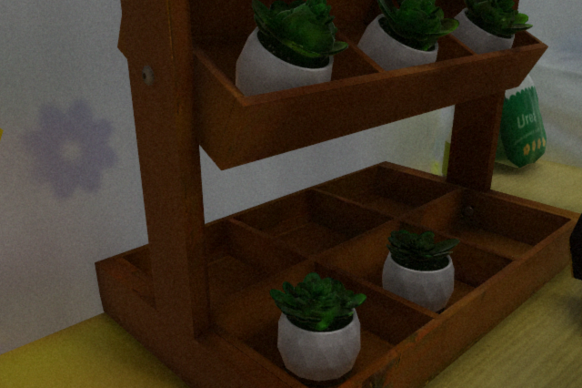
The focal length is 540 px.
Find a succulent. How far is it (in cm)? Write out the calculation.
Pixel: (288, 56)
Edge pixels: (243, 48), (347, 43)
Apparent size = sqrt((347 - 243)^2 + (48 - 43)^2) = 104 px
Physical size ≈ 6.4 cm
Distance from the camera = focal length * physical size / apparent size = 540 * 6.4 / 104 = 33.2 cm
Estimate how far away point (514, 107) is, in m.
0.745
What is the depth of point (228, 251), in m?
0.565
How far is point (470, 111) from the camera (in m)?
0.600
